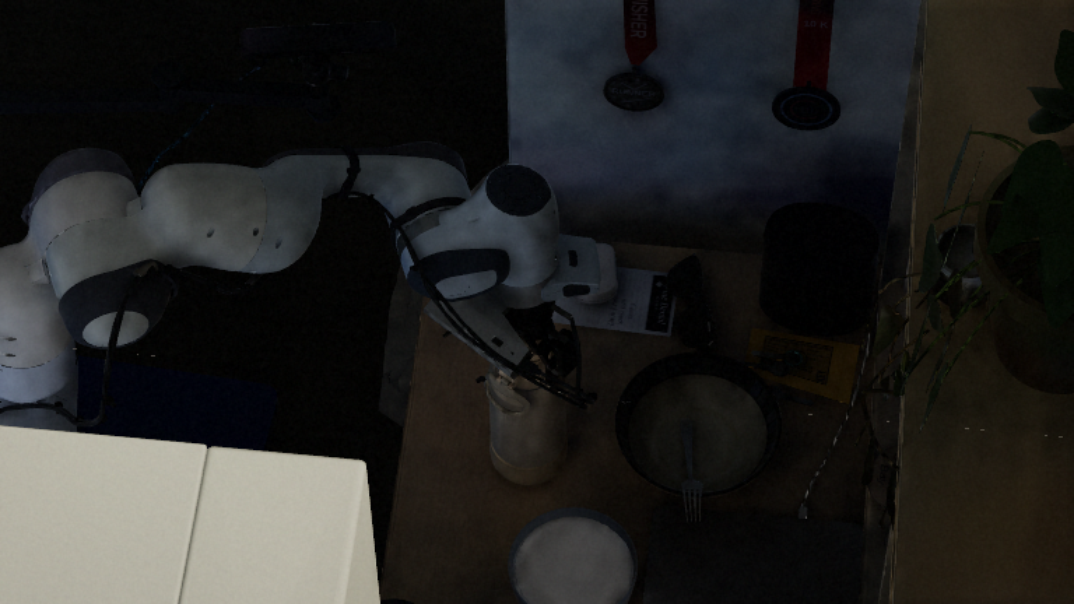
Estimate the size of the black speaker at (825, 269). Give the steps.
Real span ≈ 13.8 cm
Edge pixels: (762, 262), (875, 276)
Span in pixels = √((875 − 762)² + (276 − 262)²) = 114 px
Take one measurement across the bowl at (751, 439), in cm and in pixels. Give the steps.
Real span ≈ 20.1 cm
Edge pixels: (615, 425), (781, 425)
Span in pixels = 781 − 615 = 166 px
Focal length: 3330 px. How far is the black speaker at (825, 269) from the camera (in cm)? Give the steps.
Distance from the camera = focal length × real span / span in pixels = 3330 × 13.8 / 114 = 403.1 cm
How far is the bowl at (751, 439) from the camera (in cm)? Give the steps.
Distance from the camera = focal length × real span / span in pixels = 3330 × 20.1 / 166 = 403.2 cm
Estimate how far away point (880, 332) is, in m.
3.372
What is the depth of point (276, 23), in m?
5.380
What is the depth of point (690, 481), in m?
3.979
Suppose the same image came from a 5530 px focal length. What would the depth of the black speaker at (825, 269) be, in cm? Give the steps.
Distance from the camera = focal length × real span / span in pixels = 5530 × 13.8 / 114 = 669.4 cm
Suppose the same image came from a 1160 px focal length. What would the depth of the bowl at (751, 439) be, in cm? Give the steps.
Distance from the camera = focal length × real span / span in pixels = 1160 × 20.1 / 166 = 140.5 cm
